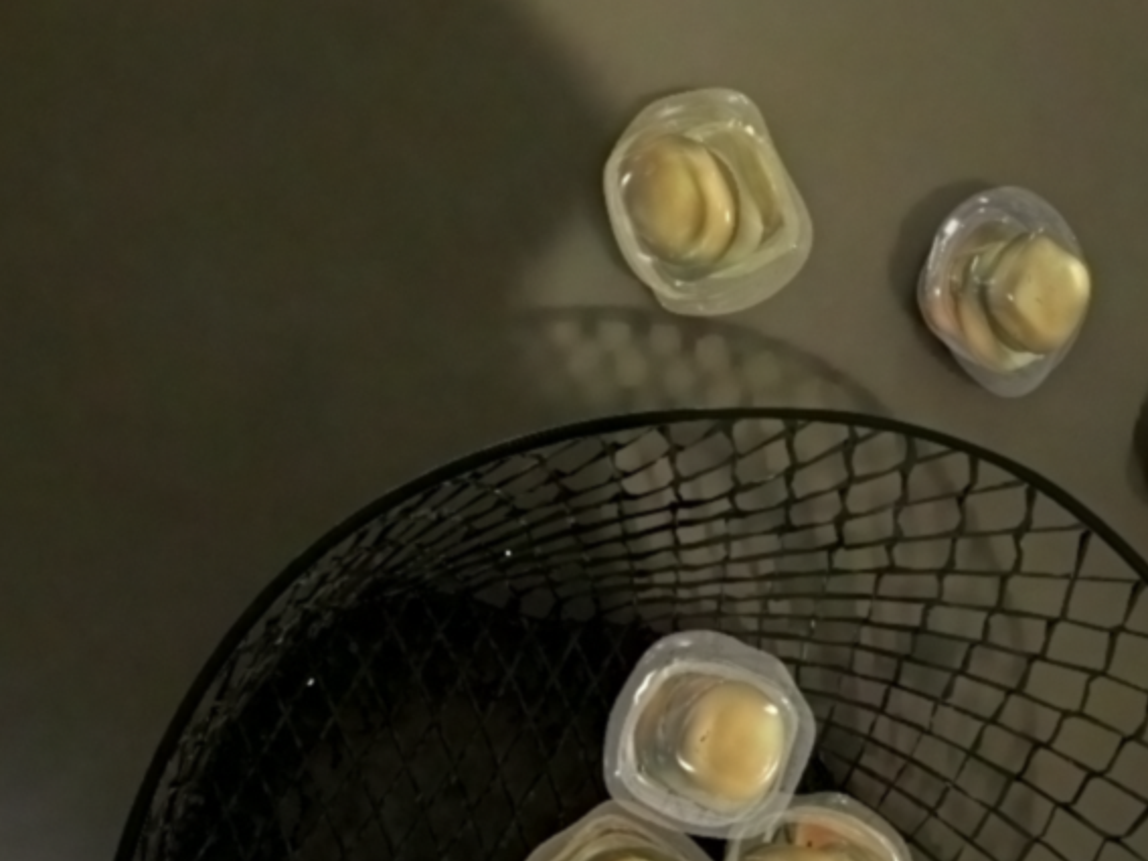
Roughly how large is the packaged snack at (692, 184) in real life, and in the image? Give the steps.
Actual span ≈ 5.1 cm
Edge pixels: (650, 99), (751, 305)
Apparent span = √((751 - 650)² + (305 - 99)²) = 229 px
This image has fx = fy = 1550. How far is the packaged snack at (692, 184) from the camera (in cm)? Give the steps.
Distance = focal length × actual span / apparent span = 1550 × 5.1 / 229 = 34.5 cm
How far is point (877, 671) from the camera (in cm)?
35.9
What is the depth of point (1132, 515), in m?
0.38
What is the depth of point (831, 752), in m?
0.34
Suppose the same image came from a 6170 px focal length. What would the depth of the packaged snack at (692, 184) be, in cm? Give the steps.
Distance = focal length × actual span / apparent span = 6170 × 5.1 / 229 = 137.4 cm
